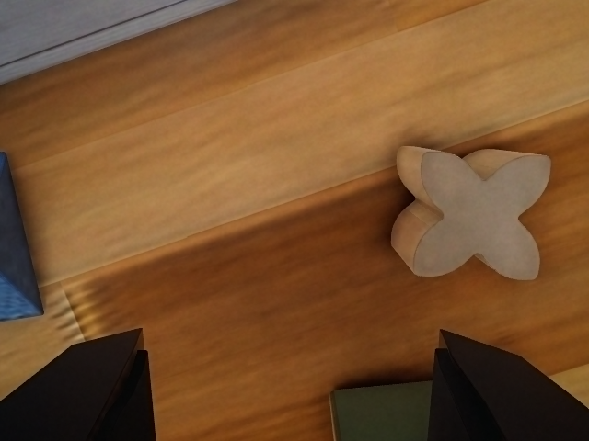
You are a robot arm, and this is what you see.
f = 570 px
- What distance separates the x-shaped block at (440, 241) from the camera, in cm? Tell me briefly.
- The camera is 10.8 cm from the x-shaped block at (440, 241).
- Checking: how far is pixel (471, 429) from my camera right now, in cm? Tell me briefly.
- Depth: 6.2 cm.
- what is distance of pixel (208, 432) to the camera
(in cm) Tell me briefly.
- 14.2 cm, roughly.
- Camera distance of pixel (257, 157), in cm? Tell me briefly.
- It's 13.1 cm away.
